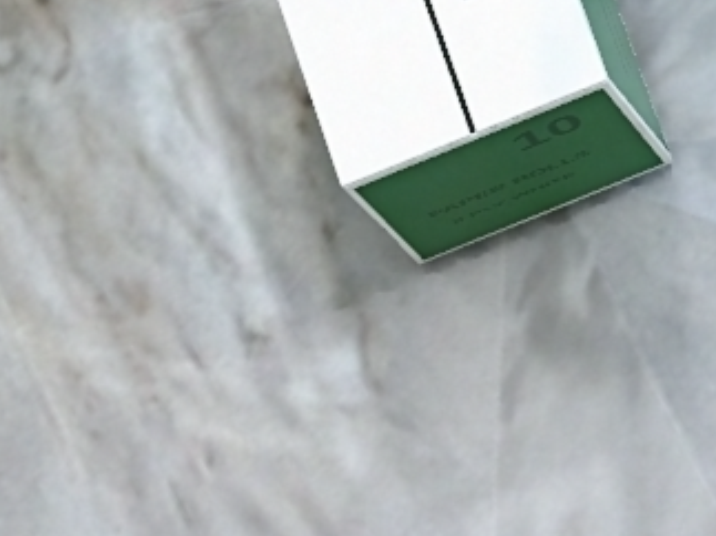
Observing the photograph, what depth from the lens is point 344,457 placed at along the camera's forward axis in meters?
4.46

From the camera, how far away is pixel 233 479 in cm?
448.0

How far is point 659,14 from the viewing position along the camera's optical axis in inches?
176.82

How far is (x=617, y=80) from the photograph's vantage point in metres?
4.32

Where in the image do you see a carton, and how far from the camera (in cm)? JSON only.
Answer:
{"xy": [428, 58], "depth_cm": 431.0}

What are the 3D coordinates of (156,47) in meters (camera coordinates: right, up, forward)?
(-0.145, 0.159, 4.609)

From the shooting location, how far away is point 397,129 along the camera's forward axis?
4304 millimetres

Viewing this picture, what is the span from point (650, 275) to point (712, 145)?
0.10 m

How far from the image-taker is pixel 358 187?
431.4 centimetres

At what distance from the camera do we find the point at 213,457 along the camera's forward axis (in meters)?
4.49

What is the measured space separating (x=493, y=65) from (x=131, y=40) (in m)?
0.41

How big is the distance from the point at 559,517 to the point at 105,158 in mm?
452

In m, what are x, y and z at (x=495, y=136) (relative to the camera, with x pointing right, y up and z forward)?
(0.092, 0.089, 4.301)

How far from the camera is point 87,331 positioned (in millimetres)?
4553

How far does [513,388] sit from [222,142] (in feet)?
0.98
